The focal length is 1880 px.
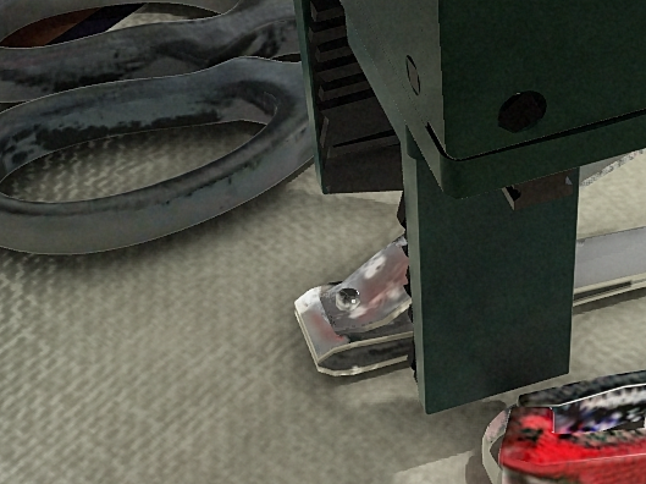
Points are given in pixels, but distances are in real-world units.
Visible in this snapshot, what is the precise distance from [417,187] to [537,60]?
0.228ft

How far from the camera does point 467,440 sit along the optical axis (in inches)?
12.35

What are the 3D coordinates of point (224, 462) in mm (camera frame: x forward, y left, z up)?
(314, 16, -37)

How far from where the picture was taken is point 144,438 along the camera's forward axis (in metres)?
0.319

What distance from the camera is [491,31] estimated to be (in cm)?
18.8

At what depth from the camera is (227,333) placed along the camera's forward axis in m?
0.335

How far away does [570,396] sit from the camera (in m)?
0.304

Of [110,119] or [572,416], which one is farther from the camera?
[110,119]

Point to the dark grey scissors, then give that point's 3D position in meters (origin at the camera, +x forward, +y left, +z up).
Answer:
(121,99), at (0.365, 0.039, 0.028)

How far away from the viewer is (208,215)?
1.153 feet

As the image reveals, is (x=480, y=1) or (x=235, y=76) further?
(x=235, y=76)

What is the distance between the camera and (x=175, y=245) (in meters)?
0.352

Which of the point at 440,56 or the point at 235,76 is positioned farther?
the point at 235,76

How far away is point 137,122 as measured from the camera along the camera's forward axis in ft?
1.210

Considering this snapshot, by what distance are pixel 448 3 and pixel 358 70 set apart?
0.131 m

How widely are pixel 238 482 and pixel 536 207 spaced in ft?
0.244

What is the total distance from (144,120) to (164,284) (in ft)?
0.131

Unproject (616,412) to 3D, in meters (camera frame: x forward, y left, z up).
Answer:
(0.309, -0.048, -0.028)
